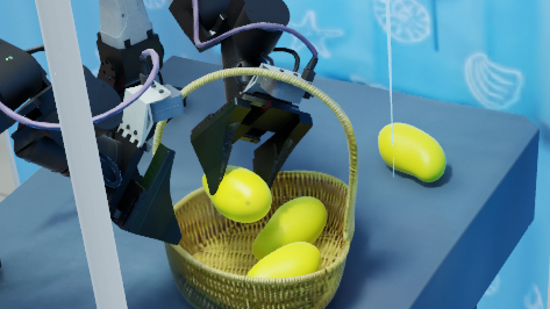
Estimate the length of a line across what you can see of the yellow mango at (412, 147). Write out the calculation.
Real size ≈ 6.2 cm
Edge pixels: (403, 172), (420, 130)
Size in the image = √((420 − 403)² + (172 − 130)²) = 45 px
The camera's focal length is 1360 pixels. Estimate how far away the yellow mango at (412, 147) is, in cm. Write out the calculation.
Depth = focal length × real size / size in the image = 1360 × 6.2 / 45 = 187.4 cm
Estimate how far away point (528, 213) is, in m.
1.998
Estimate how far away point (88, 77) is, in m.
1.378
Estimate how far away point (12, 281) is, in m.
1.739
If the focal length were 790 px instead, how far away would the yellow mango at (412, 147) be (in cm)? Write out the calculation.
Depth = focal length × real size / size in the image = 790 × 6.2 / 45 = 108.8 cm
